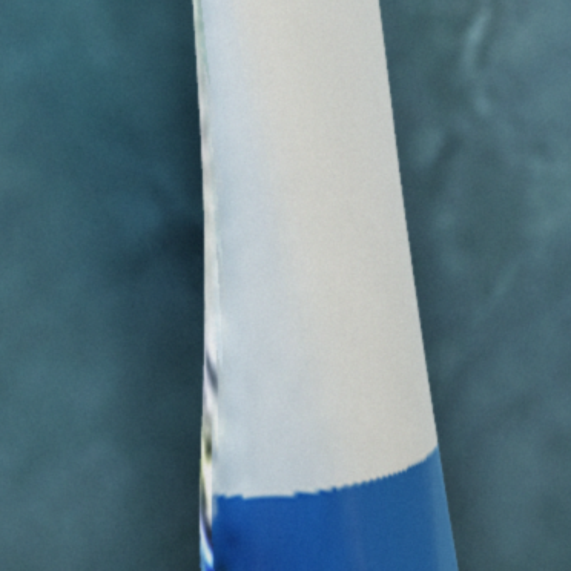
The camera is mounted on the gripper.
Of the two, point (366, 246) and point (39, 155), the farther is point (39, 155).
The direct distance between point (75, 63) and point (40, 548) works out to 61 millimetres.
In the comparison between point (223, 115) and point (75, 63), the closer to the camera is point (223, 115).
The 3D distance between point (223, 115) and point (172, 2) comes to 52 millimetres.
Point (565, 316) is at a depth of 178 millimetres.
Point (172, 2) lies at roughly 176 millimetres from the camera.
